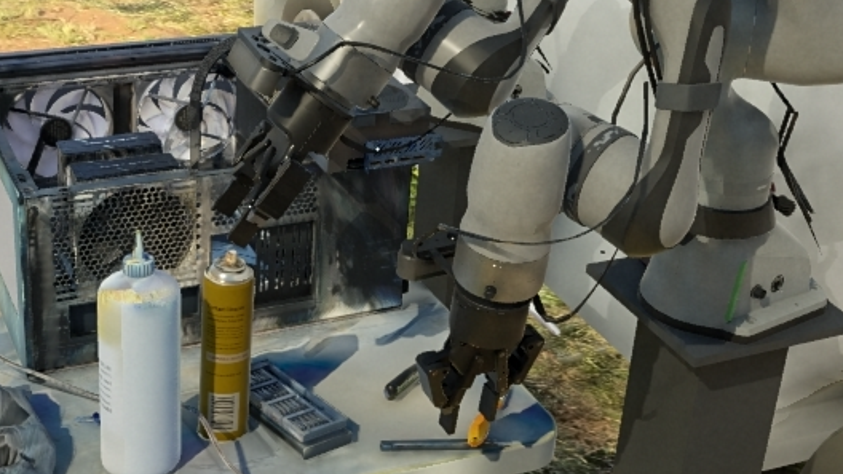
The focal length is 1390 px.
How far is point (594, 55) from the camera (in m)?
2.503
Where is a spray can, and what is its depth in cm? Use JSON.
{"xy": [216, 393], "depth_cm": 147.4}
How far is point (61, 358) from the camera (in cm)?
161.6
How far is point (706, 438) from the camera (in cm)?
167.9
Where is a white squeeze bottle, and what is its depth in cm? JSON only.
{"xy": [125, 414], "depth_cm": 138.7}
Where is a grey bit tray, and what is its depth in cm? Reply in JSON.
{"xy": [273, 398], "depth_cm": 154.8}
